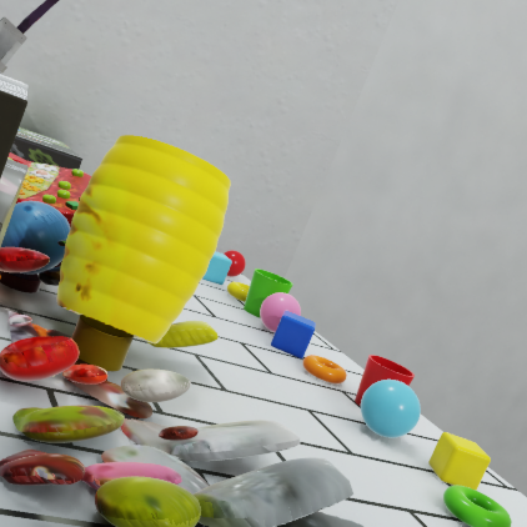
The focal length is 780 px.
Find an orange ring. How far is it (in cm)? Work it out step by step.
Location: (319, 365)
Edges: (303, 359), (344, 379)
Size in the image = √((344 - 303)² + (379 - 359)²) = 46 px
Real size ≈ 4.1 cm
Depth = focal length · real size / size in the image = 780 · 4.1 / 46 = 69.5 cm
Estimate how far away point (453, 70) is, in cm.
133.6
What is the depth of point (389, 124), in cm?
132.9
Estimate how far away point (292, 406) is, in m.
0.60
